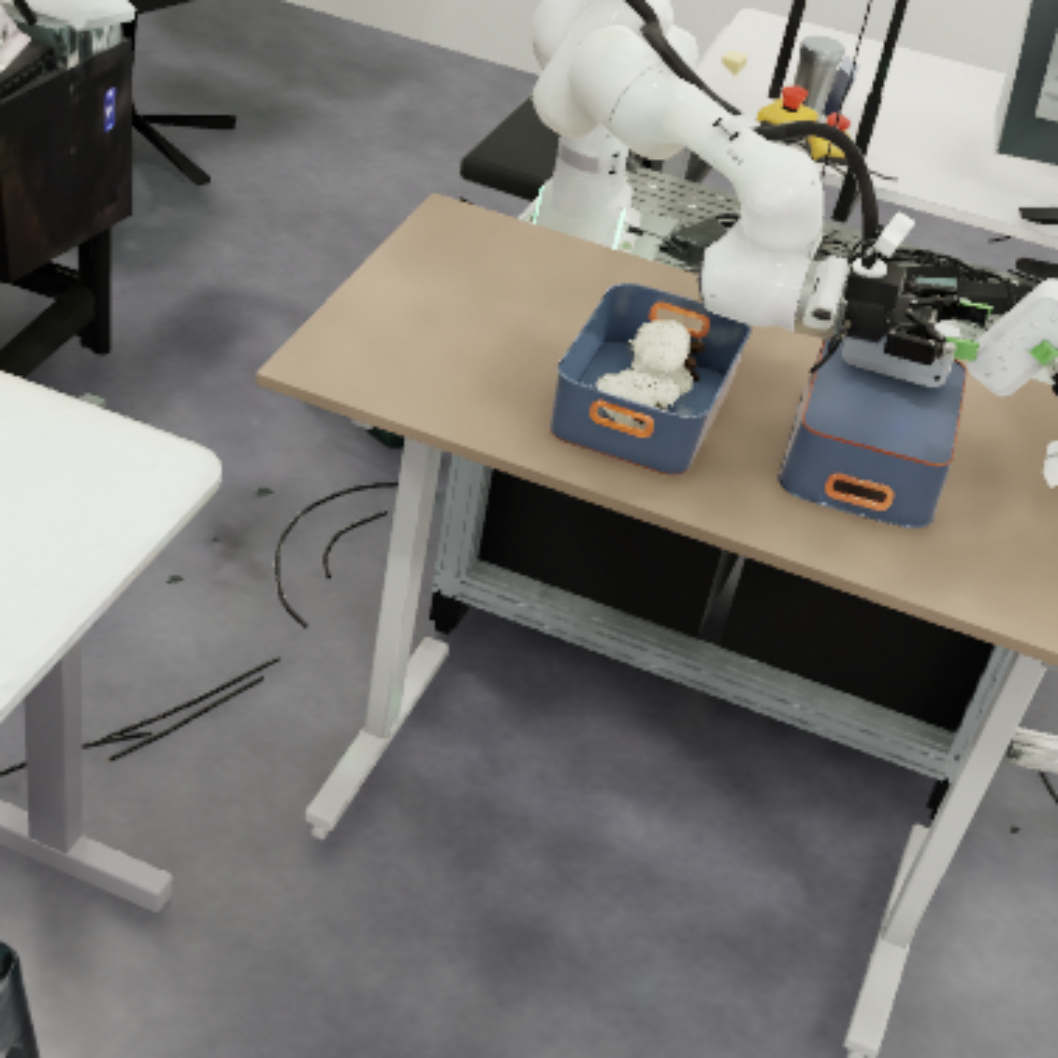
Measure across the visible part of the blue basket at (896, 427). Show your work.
Actual size ≈ 19.7 cm
Edge pixels: (797, 406), (953, 451)
Size in pixels = sqrt((953 - 797)^2 + (451 - 406)^2) = 162 px
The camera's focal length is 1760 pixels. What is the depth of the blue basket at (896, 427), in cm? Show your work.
Distance from the camera = focal length * actual size / size in pixels = 1760 * 19.7 / 162 = 214.0 cm
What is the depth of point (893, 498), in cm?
216.8
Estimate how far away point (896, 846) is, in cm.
303.1
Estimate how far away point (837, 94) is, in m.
2.98
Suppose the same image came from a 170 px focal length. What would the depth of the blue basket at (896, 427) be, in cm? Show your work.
Distance from the camera = focal length * actual size / size in pixels = 170 * 19.7 / 162 = 20.7 cm
